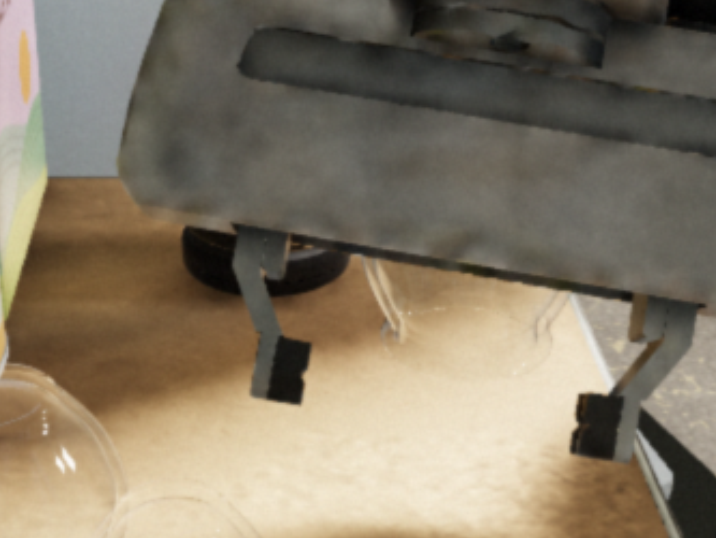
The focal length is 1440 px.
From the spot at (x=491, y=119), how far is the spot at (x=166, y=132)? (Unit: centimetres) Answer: about 8.9 cm
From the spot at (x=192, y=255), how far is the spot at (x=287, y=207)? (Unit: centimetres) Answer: about 26.1 cm
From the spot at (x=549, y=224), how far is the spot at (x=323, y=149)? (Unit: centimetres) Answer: about 6.5 cm
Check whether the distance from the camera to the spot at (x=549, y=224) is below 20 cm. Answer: no
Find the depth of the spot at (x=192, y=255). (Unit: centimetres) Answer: about 64.5 cm
